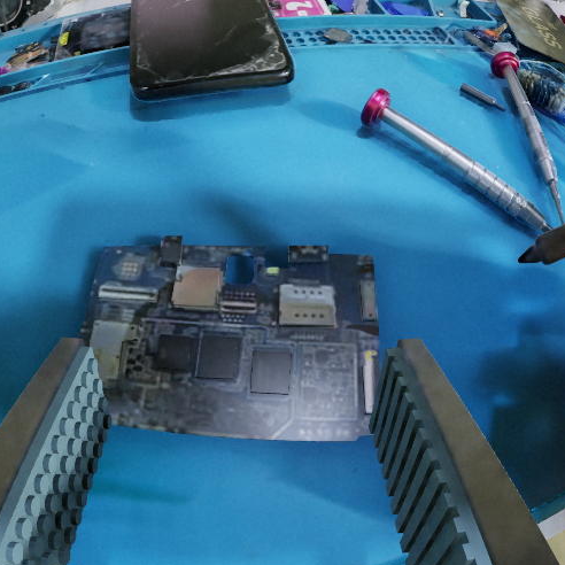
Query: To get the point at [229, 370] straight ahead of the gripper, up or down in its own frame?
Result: down
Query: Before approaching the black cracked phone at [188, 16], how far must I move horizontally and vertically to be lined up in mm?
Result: left by 30, up by 88
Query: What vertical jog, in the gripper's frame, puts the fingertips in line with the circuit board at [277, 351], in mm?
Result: down by 18
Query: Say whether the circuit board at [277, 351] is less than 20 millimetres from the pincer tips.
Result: no
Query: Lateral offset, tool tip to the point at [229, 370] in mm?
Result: left by 4
